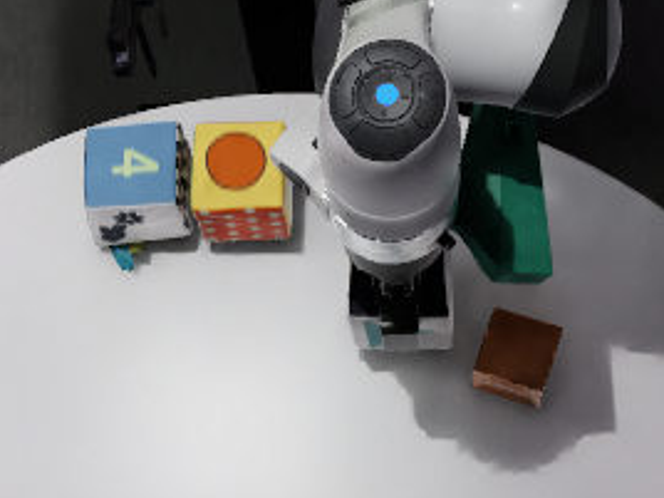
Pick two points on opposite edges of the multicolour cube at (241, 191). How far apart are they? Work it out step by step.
Physical size ≈ 10.0 cm
Opposite edges: (241, 121), (241, 239)
Size in pixels = 239 - 121 = 118 px
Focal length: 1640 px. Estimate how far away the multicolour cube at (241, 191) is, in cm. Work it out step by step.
Depth = focal length * physical size / size in pixels = 1640 * 10.0 / 118 = 139.0 cm
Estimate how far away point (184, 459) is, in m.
1.331
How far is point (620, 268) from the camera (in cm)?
131.0
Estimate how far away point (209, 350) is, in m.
1.354
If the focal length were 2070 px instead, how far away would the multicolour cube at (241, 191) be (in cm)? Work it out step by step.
Depth = focal length * physical size / size in pixels = 2070 * 10.0 / 118 = 175.4 cm
